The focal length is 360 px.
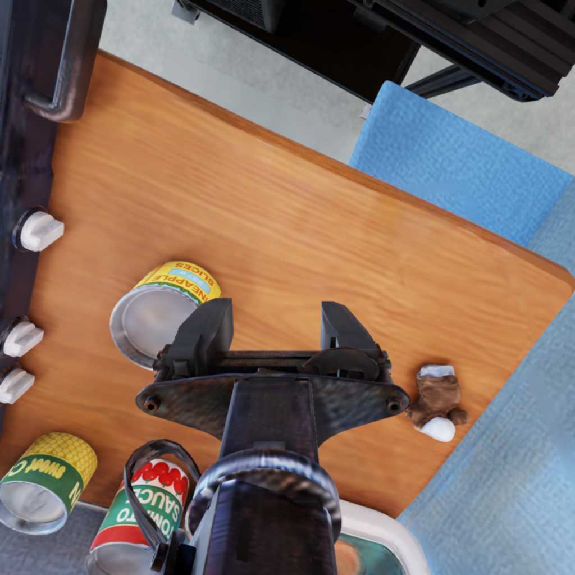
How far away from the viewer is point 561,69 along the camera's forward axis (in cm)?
25.0

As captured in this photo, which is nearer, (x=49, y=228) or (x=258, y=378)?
(x=258, y=378)

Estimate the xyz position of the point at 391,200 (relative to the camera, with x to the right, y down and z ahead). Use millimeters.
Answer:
(77, -65, 268)

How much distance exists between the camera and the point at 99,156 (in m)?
0.26

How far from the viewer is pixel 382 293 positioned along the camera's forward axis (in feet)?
0.97

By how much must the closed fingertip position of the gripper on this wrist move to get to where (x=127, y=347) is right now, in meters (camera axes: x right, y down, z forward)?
(-0.106, 0.024, 0.057)

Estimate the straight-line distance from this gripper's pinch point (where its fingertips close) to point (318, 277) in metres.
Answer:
0.10

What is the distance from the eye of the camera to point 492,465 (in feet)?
1.38

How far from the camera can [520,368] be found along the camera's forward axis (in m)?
0.43

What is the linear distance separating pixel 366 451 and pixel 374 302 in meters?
0.16

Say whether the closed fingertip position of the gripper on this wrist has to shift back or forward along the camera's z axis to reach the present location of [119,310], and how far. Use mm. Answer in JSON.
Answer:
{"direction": "forward", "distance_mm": 45}

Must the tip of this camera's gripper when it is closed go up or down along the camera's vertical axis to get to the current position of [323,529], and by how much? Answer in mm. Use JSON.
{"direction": "down", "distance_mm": 38}

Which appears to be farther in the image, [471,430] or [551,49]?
[471,430]

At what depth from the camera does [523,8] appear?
241 mm

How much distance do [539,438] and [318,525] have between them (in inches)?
16.05

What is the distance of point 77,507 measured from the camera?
1.274 ft

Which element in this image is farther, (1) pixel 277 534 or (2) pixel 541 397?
(2) pixel 541 397

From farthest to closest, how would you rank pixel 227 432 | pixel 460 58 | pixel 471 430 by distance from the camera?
pixel 471 430
pixel 460 58
pixel 227 432

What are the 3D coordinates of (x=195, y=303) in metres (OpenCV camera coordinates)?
(-0.060, 0.010, 0.237)

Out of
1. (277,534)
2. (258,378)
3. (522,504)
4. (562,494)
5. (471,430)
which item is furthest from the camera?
(471,430)

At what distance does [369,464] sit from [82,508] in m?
0.31

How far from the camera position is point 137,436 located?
13.86 inches

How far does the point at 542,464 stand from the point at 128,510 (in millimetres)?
402

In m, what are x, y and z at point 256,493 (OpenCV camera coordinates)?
(-0.007, 0.049, 0.085)

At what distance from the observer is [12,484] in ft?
1.02

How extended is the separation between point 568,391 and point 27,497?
0.52 m

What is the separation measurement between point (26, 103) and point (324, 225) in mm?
201
